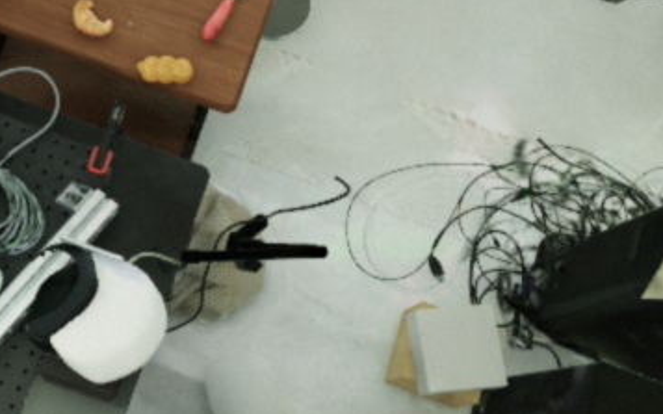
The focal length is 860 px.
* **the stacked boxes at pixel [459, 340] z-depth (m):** 1.91
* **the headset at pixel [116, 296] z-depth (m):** 1.05
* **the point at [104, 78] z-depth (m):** 2.00
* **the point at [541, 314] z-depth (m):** 2.08
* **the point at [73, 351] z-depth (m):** 1.00
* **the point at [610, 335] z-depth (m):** 1.99
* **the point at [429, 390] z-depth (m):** 1.86
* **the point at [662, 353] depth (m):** 2.00
